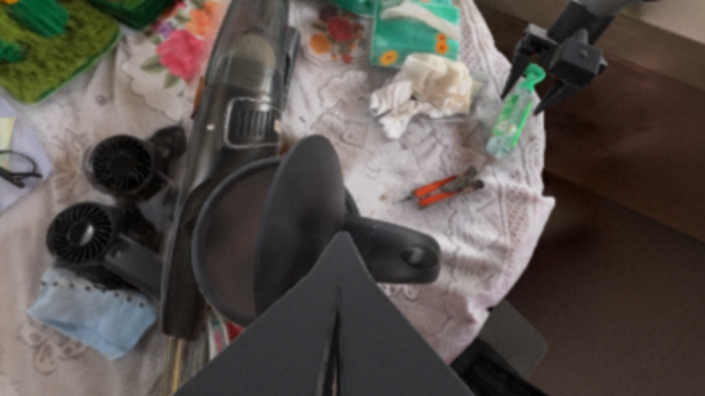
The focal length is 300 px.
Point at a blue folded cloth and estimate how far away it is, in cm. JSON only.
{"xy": [75, 300], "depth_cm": 38.6}
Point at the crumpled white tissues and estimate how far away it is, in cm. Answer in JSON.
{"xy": [452, 83], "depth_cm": 45.1}
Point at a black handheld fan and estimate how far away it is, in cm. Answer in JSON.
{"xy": [75, 232], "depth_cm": 38.6}
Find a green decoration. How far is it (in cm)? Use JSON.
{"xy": [27, 53], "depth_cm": 48.4}
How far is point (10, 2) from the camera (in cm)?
43.1
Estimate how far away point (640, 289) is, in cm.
119.1
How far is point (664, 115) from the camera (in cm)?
83.6
